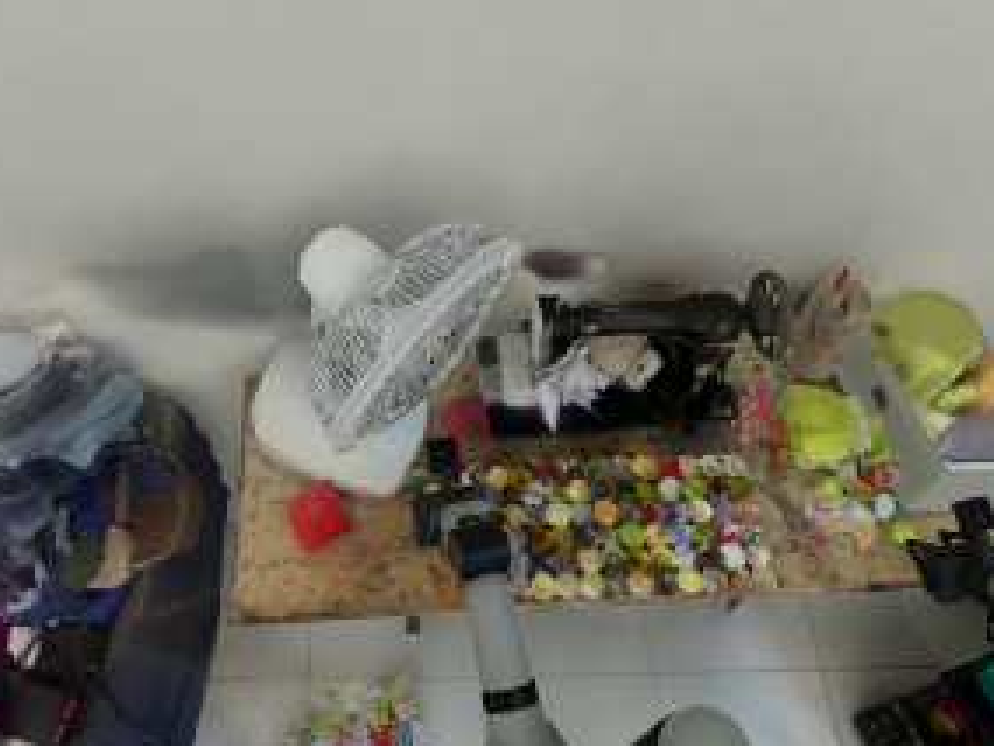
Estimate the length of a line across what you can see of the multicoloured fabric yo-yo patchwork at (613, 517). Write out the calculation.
Actual size: about 19.1 cm
Edge pixels: (612, 465), (616, 594)
Size in the image = sqrt((616 - 612)^2 + (594 - 465)^2) = 129 px
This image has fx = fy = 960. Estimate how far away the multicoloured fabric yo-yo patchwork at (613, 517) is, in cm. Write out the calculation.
Distance from the camera = focal length * actual size / size in the image = 960 * 19.1 / 129 = 142.1 cm
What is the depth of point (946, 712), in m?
1.720
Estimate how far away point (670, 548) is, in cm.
139.8
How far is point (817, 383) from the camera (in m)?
1.565
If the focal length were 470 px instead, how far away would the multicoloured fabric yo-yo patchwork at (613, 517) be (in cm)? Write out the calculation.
Distance from the camera = focal length * actual size / size in the image = 470 * 19.1 / 129 = 69.6 cm
